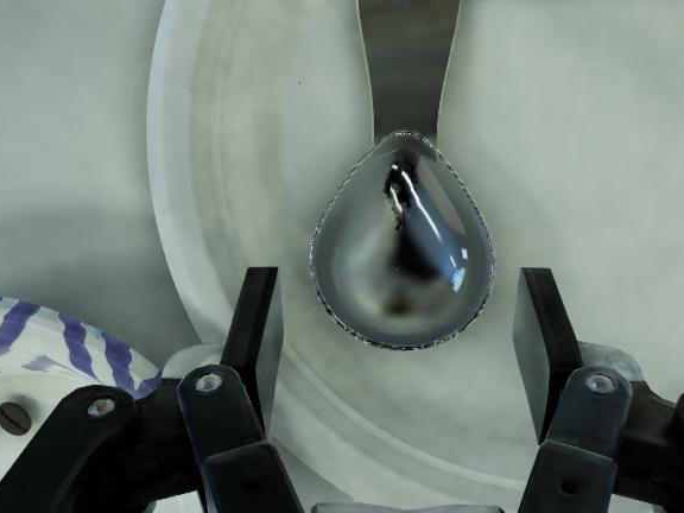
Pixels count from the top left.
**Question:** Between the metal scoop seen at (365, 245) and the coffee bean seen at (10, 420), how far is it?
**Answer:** approx. 4.5 inches

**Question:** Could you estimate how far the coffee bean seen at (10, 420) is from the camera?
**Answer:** approx. 8.7 inches

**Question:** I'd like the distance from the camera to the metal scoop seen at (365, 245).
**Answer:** approx. 8.3 inches

